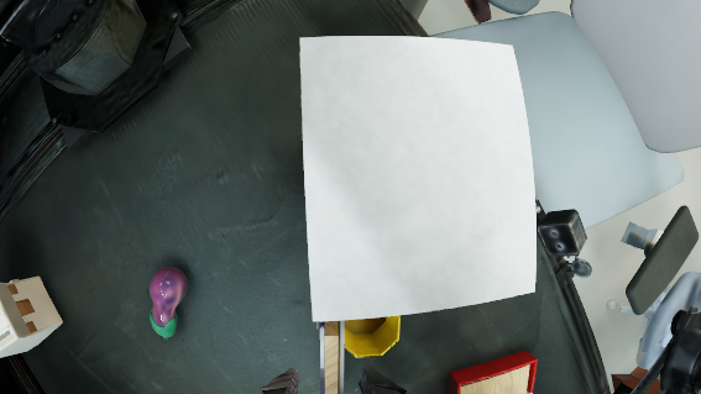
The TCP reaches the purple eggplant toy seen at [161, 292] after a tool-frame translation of 16.0 centimeters left, 1.2 centimeters up and 10.1 centimeters forward.
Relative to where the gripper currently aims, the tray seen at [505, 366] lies 19.6 centimeters right and 8.8 centimeters down.
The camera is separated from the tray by 28.2 centimeters.
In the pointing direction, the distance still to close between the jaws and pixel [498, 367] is 12.3 centimeters.
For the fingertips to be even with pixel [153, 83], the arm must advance 11.0 centimeters.
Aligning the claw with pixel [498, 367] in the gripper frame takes 18.8 centimeters right and 8.9 centimeters down.
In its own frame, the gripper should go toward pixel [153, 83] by 17.9 centimeters left and 21.8 centimeters up.
